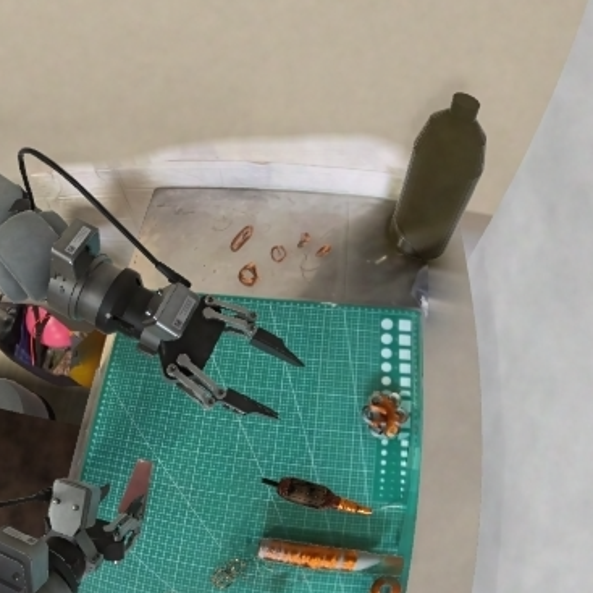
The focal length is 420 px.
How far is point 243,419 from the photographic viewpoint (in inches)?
21.33

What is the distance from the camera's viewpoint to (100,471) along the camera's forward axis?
1.613 ft

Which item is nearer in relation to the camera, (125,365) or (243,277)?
(125,365)

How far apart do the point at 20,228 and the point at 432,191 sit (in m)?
0.50

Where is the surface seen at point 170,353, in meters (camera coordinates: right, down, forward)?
(-0.114, 0.051, 0.370)

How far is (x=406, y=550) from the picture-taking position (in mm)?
463

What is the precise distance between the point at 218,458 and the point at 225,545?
0.380 feet

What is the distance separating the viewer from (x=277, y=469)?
1.675 feet

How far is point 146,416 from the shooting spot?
536 millimetres

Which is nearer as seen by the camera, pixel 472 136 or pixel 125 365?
pixel 472 136

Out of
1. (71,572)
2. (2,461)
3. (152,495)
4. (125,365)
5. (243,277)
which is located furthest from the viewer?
(2,461)

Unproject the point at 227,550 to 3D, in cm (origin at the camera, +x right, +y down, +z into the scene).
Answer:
(-7.5, 31.4, 45.4)

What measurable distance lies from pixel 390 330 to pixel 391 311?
33 millimetres

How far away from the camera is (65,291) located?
1.133 ft

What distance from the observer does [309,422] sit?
0.54 meters

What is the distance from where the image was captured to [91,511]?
0.31m

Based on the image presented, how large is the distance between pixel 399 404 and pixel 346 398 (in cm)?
7.4
